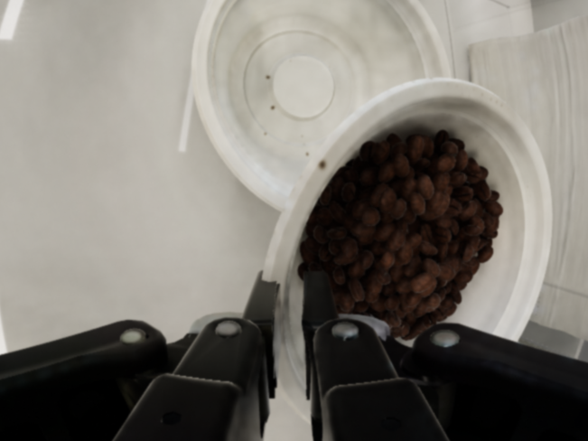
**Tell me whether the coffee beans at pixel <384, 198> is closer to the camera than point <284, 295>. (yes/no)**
no

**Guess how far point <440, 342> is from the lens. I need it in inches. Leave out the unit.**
2.2

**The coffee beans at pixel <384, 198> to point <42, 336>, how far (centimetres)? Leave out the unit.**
22.3

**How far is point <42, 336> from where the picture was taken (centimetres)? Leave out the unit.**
17.4

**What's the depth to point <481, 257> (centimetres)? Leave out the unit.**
15.8

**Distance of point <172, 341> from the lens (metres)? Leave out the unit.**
0.207

